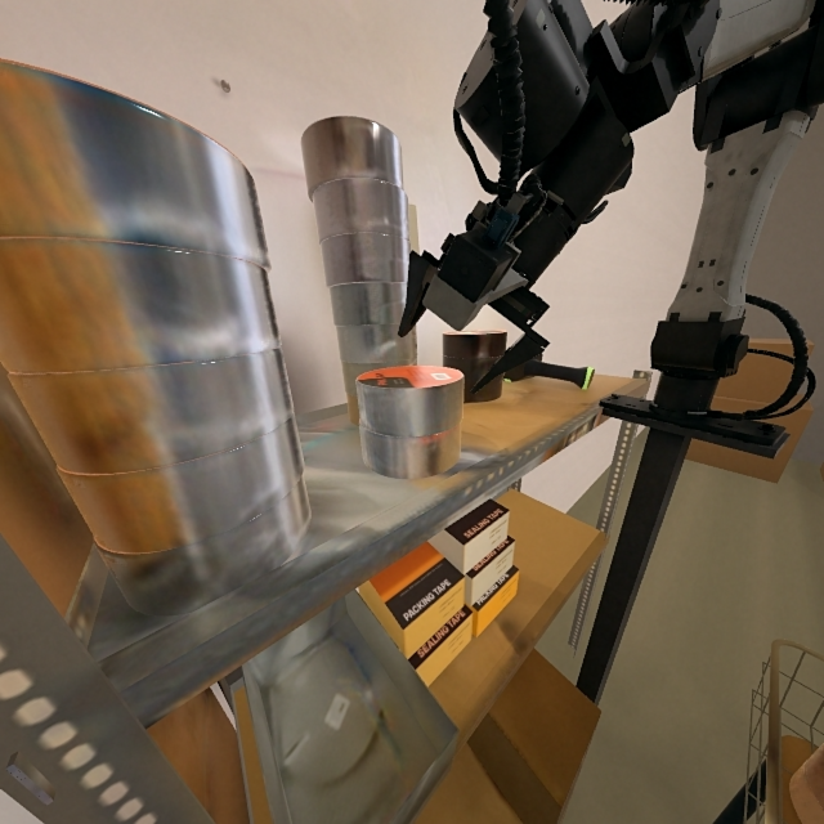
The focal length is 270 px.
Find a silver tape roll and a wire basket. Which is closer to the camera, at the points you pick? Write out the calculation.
Silver tape roll: at (430, 388), depth ≈ 26.3 cm
Wire basket: at (777, 740), depth ≈ 33.1 cm
Depths: 26.3 < 33.1
Closer: silver tape roll
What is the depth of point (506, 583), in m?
0.60
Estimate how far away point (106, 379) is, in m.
0.12
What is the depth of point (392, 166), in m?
0.32
